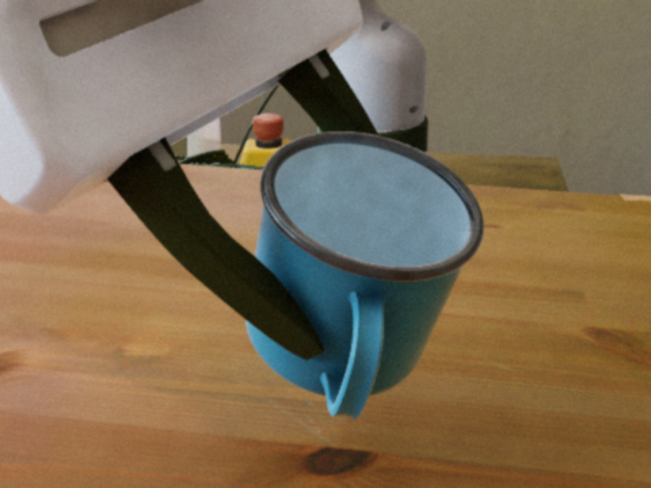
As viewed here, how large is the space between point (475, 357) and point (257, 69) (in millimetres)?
202

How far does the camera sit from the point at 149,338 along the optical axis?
49.6 cm

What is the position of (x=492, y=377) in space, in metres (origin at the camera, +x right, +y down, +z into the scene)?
(0.085, 0.068, 0.463)

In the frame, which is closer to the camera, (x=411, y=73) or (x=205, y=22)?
(x=205, y=22)

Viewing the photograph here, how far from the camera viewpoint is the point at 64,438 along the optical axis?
1.344 feet

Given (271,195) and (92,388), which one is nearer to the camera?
(271,195)

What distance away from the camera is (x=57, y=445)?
0.405m

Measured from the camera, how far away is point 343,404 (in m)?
0.331

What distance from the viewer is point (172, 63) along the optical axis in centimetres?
34.4

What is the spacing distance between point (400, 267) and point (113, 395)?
0.185 meters

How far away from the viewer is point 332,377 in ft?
1.195

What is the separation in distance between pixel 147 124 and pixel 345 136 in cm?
9.4

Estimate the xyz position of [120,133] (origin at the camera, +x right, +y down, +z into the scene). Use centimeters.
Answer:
(-7.1, -3.8, 31.5)

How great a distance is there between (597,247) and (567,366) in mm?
173

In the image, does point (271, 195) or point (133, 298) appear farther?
point (133, 298)

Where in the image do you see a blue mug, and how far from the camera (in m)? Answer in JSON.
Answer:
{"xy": [383, 205], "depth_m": 0.407}

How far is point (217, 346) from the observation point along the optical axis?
48.9cm

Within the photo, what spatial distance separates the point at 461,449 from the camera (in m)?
0.406
